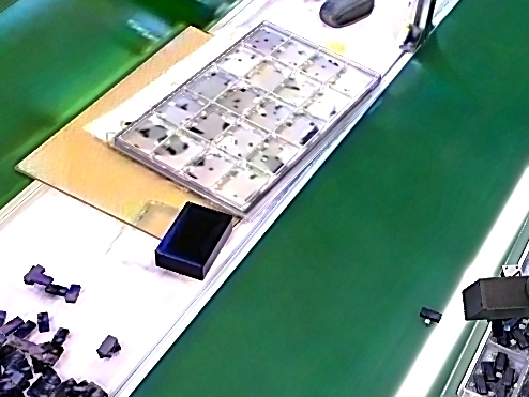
Give me the width of the black rectangular block at (187, 232), please. [metres] -> 0.09m
Distance from the green conveyor belt at (310, 345) to the black rectangular block at (187, 232)? [metres] -> 0.27m
What's the depth to the green conveyor belt at (310, 345)? [metres] -> 1.35m
